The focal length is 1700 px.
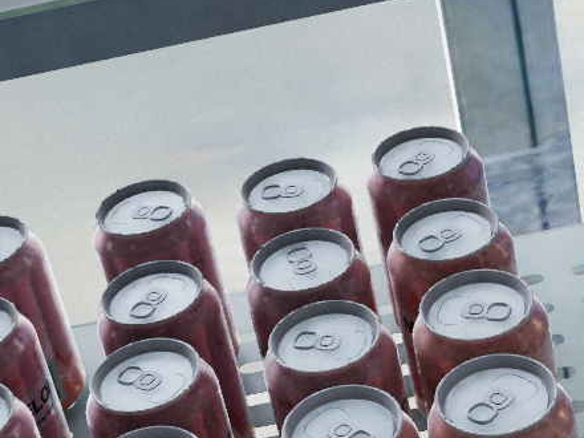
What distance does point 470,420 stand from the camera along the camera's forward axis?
73.9 cm

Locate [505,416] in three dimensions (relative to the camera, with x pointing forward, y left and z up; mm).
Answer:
(738, -91, -84)

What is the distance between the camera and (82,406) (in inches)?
38.43

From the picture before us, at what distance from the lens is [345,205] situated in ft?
2.983

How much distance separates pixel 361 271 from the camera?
0.852 metres

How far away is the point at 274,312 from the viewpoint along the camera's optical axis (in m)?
0.842

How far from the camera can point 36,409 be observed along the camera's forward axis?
2.851ft

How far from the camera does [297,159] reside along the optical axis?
0.935 meters

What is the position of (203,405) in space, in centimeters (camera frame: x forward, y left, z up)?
(79.4, 4.1, -8.6)

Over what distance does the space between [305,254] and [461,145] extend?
0.118m

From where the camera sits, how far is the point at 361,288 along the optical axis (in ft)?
2.778

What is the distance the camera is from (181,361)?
0.814 meters

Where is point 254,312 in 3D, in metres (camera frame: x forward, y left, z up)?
(0.854, 0.019, -0.047)
